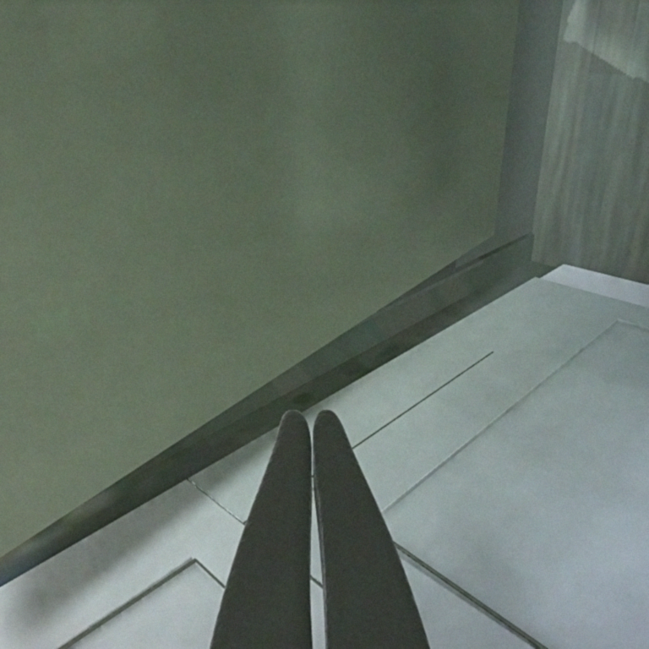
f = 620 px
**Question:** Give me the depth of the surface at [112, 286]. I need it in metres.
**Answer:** 0.314 m

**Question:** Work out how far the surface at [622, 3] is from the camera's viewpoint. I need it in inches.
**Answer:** 29.0 in

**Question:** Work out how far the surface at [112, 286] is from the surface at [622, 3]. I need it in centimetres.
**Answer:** 72.1 cm

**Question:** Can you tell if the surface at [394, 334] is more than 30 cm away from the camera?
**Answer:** yes

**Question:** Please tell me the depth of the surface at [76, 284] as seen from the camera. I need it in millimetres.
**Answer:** 296 mm

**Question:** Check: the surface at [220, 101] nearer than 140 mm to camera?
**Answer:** no

